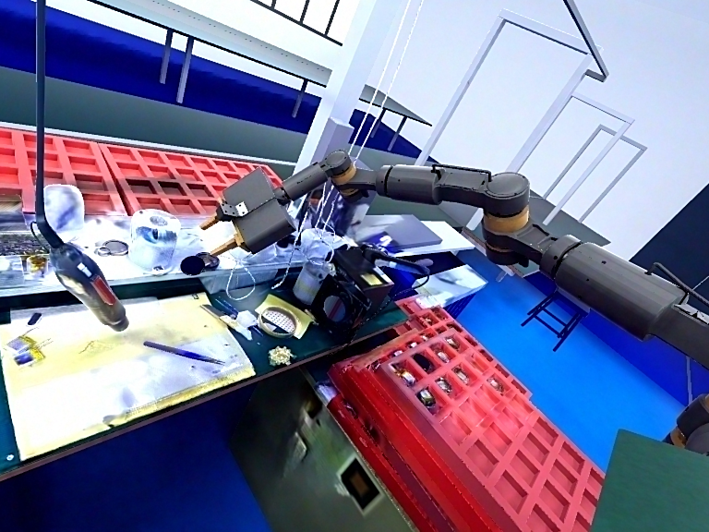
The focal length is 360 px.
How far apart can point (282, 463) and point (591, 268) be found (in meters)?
0.930

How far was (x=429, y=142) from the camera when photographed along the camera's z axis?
7.064 ft

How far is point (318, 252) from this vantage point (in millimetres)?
919

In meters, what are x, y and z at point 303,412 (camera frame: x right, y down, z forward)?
(-0.129, 0.373, 0.921)

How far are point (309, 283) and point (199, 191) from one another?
422mm

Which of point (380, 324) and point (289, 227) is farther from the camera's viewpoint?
point (380, 324)

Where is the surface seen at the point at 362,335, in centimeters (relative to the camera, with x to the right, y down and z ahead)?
(2.1, 17.5, 90.4)

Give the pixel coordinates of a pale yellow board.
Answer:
(75,400)

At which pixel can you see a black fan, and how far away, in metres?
(340,315), 0.833 metres

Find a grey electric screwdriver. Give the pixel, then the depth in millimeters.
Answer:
[88, 290], 457 millimeters

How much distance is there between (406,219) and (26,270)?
1.133 m

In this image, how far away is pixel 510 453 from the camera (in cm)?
72.9

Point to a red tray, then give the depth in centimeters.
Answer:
(373, 459), 76.9 centimeters

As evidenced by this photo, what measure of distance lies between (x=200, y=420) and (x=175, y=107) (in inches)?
49.78

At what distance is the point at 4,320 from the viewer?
0.566 meters

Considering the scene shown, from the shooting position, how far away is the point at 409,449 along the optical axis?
2.358ft

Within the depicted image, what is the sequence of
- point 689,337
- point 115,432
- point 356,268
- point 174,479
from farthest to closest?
point 174,479, point 356,268, point 115,432, point 689,337

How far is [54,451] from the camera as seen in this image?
1.530ft

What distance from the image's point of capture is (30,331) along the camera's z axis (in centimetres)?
56.8

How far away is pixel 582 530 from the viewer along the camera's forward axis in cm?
67.7

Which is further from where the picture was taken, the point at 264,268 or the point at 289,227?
the point at 264,268
